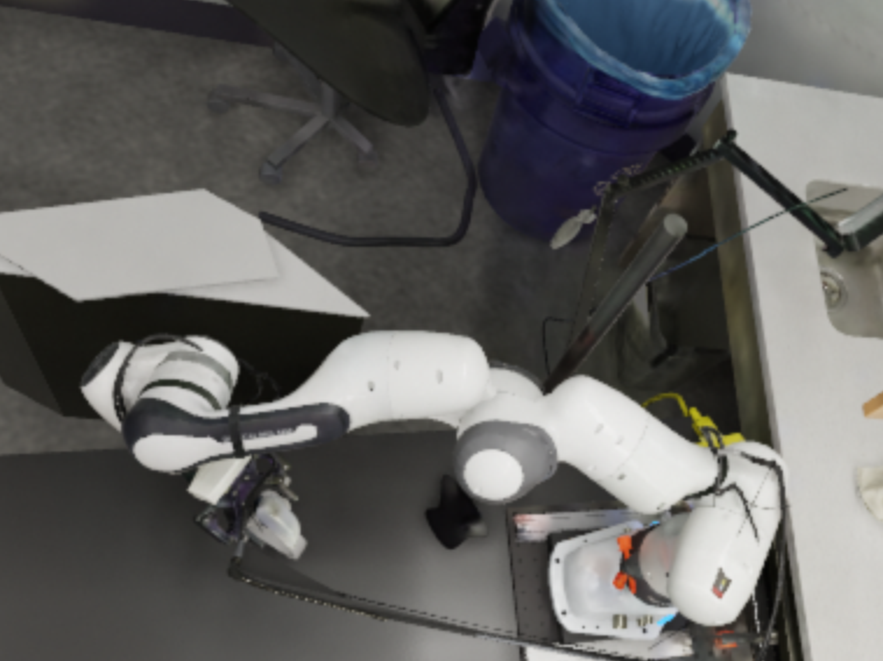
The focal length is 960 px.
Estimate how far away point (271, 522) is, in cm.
134.9
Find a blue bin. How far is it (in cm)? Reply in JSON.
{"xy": [583, 94], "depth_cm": 220.5}
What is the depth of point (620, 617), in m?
1.45
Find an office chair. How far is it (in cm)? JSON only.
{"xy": [383, 24], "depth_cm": 241.1}
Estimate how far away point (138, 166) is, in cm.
256.6
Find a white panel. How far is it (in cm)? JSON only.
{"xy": [61, 243], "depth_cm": 165.4}
